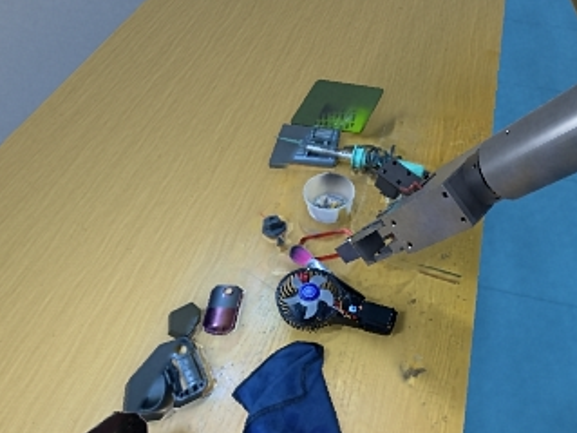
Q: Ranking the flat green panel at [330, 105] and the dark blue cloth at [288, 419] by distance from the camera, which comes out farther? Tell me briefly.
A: Probably the flat green panel.
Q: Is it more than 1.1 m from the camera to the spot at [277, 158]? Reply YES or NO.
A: NO
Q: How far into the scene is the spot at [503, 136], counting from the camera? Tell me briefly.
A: About 0.329 m.
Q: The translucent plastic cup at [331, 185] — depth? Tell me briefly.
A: Looks like 0.708 m.
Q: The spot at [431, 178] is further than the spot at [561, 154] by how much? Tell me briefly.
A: Estimated 0.128 m.
